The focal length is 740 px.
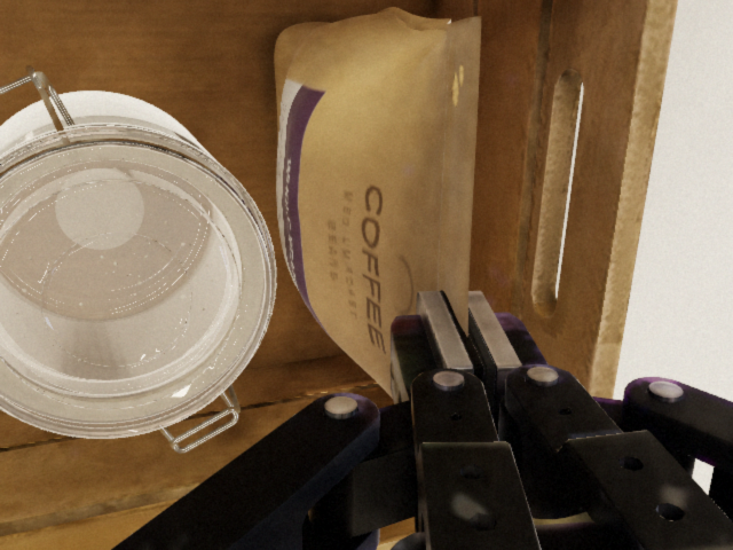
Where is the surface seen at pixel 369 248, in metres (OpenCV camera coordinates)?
(0.001, -0.007, 0.204)

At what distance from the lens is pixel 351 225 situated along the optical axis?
0.209 meters

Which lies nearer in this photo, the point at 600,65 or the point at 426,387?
the point at 426,387

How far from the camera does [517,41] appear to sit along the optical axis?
271 mm

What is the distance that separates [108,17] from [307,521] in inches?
8.96

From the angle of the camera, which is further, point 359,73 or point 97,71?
point 97,71

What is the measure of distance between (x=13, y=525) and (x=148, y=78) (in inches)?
6.69

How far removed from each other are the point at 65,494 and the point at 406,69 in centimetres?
18.6

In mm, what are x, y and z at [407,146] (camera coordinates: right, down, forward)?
(10, -32, 183)

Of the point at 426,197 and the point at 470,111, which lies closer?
the point at 470,111

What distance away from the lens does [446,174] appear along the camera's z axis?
0.503ft

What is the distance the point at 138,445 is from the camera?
0.950 feet

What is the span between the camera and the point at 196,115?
304mm

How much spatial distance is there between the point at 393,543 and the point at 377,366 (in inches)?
2.53

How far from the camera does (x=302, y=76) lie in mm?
241

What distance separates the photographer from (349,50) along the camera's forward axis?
0.231 m

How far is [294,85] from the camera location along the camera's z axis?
0.244 metres
